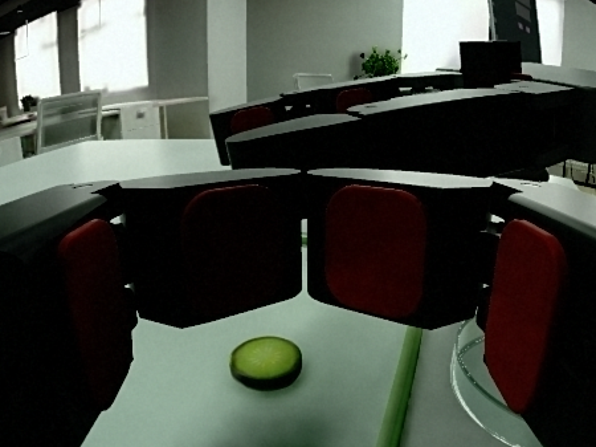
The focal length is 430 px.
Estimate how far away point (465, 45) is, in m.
0.251
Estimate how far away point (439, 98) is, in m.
0.180
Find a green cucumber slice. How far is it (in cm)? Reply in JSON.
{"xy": [266, 365], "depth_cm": 18.2}
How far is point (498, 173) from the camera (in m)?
0.196
